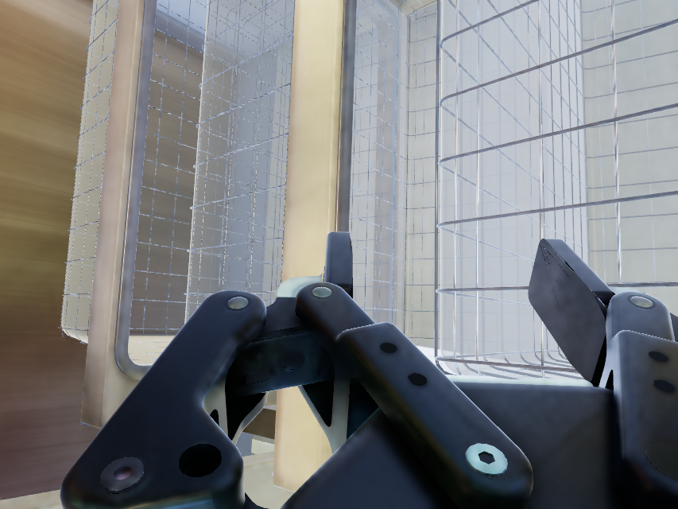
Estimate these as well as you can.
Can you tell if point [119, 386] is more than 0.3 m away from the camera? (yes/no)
Yes

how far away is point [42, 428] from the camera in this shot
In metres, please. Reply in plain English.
It's roughly 0.787 m from the lens.

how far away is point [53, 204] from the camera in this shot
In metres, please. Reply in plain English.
The depth is 0.818 m.

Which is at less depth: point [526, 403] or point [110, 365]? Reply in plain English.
Closer: point [526, 403]

